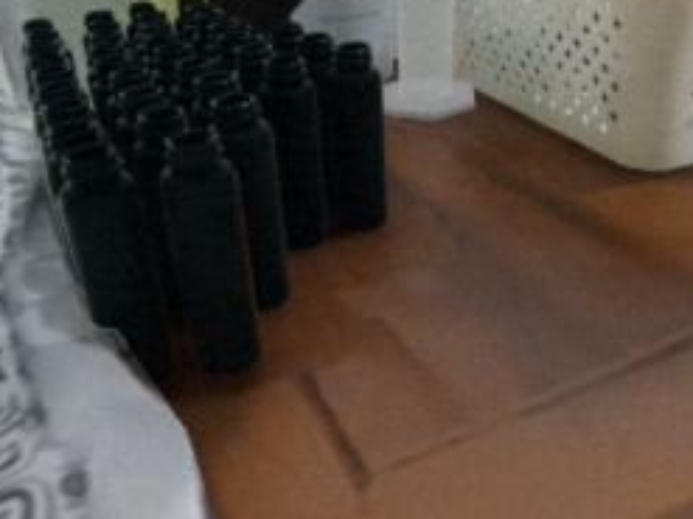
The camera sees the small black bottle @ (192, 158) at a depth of 0.156 metres.
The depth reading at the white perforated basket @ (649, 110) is 0.260 metres.
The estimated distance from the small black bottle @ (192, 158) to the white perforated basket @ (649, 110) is 0.183 metres.
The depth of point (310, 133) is 0.218 metres.
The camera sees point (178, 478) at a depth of 0.127 metres.
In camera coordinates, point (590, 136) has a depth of 0.292 metres.
